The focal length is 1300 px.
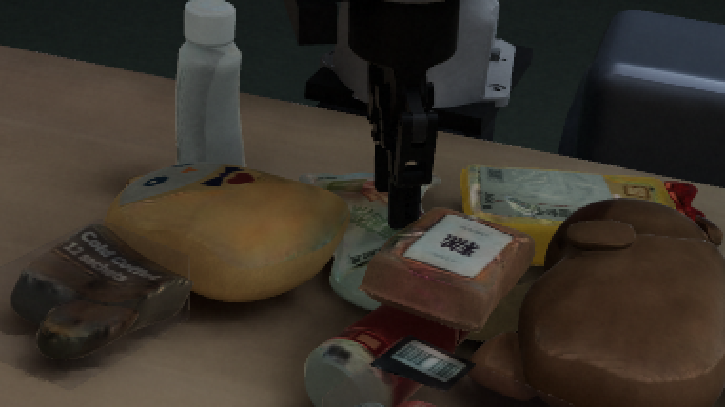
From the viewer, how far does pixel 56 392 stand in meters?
0.793

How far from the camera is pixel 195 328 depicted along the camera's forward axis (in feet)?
2.837

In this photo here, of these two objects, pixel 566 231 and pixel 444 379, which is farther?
pixel 566 231

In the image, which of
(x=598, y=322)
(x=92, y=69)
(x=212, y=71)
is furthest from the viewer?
(x=92, y=69)

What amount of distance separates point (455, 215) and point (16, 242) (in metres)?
0.325

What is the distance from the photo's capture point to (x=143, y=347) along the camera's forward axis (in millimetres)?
842

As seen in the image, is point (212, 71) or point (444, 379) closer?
point (444, 379)

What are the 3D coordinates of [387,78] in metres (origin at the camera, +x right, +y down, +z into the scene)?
(0.017, -0.086, 0.902)

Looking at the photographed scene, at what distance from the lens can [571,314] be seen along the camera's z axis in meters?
0.778

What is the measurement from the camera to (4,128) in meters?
1.112

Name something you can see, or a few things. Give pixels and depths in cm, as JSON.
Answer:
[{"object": "yellow plush toy", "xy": [280, 236], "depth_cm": 86.9}, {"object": "clear coffee bag", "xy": [35, 314], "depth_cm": 78.2}, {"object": "brown capybara plush", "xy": [594, 341], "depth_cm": 76.0}]

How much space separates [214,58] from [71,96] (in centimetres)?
24.9

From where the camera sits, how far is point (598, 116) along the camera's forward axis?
1298 millimetres

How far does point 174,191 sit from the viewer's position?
2.974 ft

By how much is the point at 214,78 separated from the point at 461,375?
372 mm

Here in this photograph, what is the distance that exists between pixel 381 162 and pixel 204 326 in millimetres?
190

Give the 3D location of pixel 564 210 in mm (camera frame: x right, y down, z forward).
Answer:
(150, 5, 962)

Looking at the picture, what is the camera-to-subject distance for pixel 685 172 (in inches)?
50.96
